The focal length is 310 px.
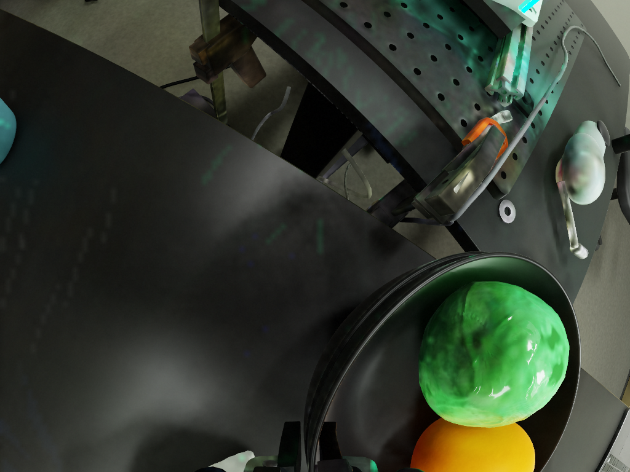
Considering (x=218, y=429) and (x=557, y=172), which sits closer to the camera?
(x=218, y=429)

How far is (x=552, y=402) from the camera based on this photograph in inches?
5.68

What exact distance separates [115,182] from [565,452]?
579 mm

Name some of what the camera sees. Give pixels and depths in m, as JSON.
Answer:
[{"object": "green ball", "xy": [512, 340], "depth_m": 0.106}, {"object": "pale rounded gadget", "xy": [585, 184], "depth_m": 0.191}, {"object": "black bowl", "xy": [354, 322], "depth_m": 0.125}]

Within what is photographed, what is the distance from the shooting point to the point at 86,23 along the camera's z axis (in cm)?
82.3

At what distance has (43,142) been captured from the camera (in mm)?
163

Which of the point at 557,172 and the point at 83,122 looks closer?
the point at 83,122

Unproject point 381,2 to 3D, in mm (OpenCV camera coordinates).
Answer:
(53, -189, 201)

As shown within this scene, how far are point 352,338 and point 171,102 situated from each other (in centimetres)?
18.9

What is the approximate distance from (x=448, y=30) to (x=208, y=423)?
14.04 inches

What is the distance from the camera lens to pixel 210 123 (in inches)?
7.64

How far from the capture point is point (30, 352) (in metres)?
0.148

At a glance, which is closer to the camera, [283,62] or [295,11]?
[295,11]

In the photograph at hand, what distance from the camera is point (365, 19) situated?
195 millimetres

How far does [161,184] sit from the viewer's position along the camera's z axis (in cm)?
18.3

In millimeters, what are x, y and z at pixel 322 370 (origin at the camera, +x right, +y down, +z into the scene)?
(3, 56, 122)

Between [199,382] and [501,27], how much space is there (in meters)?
0.350

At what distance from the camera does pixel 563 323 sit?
141 millimetres
